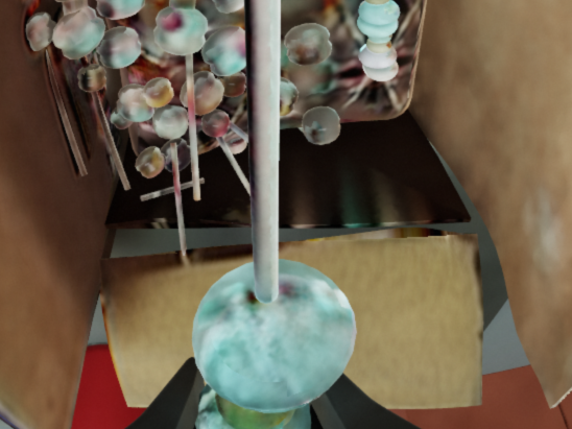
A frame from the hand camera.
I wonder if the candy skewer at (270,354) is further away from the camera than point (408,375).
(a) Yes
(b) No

b

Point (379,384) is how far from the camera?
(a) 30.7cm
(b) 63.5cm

a

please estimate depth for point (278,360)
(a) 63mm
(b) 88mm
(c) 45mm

a

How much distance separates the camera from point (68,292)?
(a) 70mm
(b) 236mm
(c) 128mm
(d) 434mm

b

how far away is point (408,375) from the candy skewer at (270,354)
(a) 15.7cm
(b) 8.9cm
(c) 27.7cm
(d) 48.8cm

c

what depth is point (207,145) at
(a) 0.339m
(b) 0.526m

a

